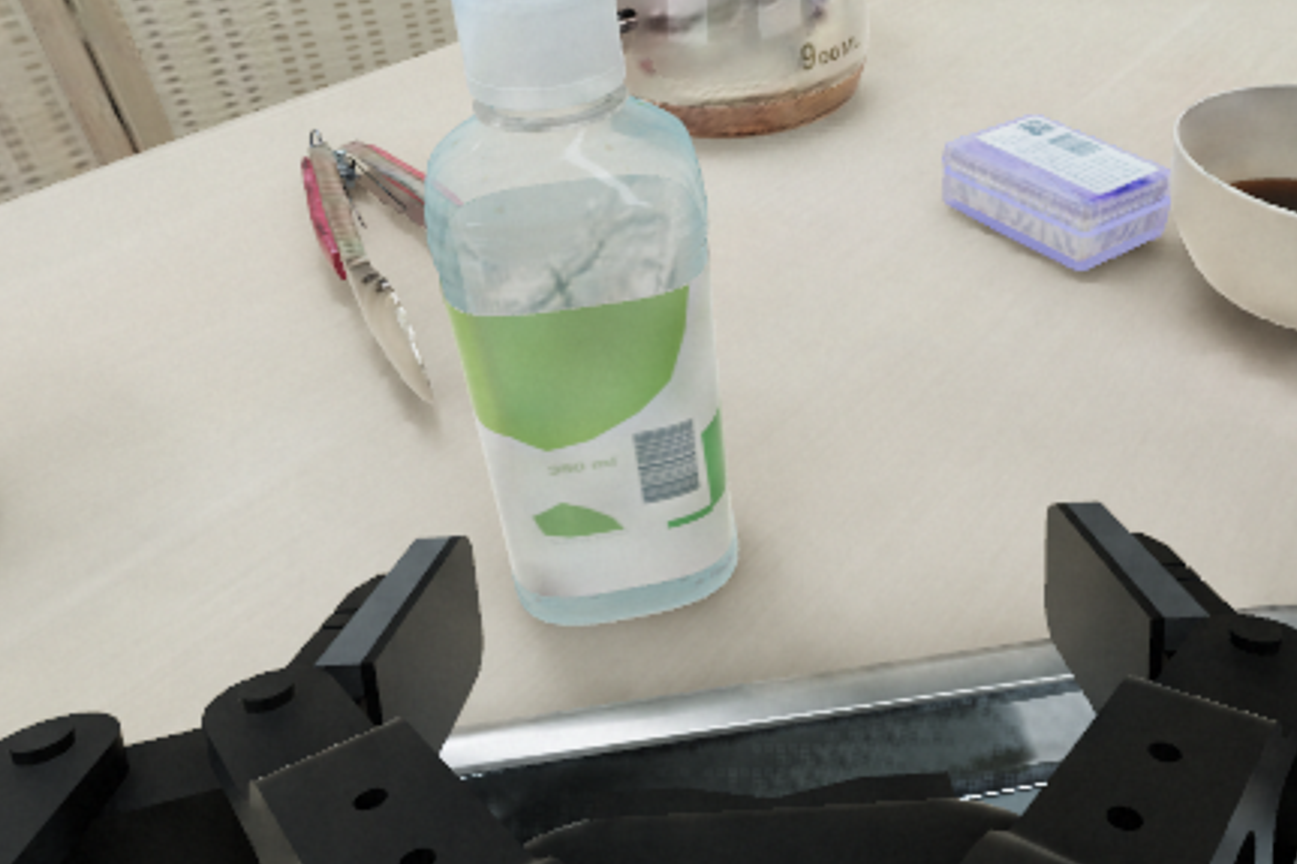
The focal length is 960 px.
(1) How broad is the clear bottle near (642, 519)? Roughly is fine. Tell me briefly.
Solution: Just about 5 centimeters.
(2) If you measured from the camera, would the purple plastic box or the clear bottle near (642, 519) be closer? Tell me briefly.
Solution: Looks like the clear bottle.
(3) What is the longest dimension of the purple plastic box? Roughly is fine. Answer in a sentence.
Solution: It's 9 centimeters long.
